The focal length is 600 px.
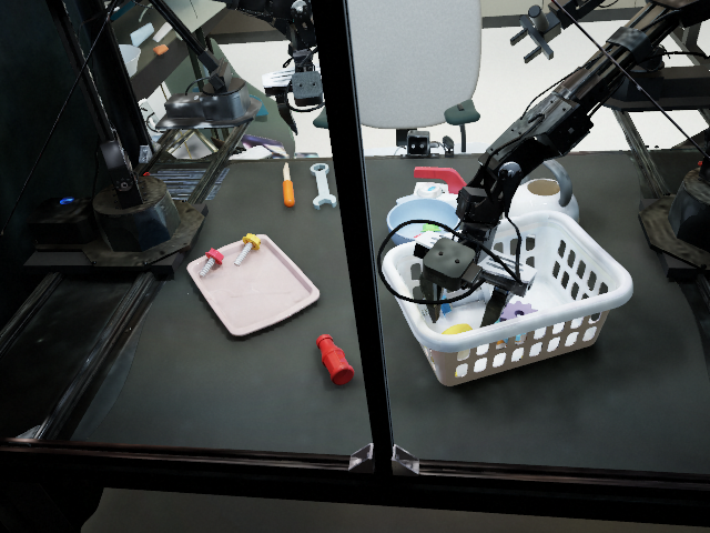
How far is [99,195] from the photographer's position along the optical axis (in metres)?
1.02

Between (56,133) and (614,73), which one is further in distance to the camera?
(56,133)

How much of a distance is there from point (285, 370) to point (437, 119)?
1214 millimetres

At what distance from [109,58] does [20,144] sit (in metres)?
0.28

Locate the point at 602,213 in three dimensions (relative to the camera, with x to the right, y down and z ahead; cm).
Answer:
(42.5, -9.0, 103.0)

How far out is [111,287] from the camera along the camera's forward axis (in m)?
1.01

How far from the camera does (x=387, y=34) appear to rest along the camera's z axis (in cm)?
171.6

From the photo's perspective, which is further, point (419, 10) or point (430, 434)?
point (419, 10)

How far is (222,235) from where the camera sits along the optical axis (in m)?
1.09

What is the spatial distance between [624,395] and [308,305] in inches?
17.75

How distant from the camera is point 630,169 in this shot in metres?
1.13

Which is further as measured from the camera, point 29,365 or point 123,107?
point 123,107

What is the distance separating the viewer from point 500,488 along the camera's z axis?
0.65 m

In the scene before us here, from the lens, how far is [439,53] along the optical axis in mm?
1724

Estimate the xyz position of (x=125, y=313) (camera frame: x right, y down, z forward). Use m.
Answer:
(-0.352, 0.072, 0.923)

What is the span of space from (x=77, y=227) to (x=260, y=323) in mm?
393

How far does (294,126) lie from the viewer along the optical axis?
108.8cm
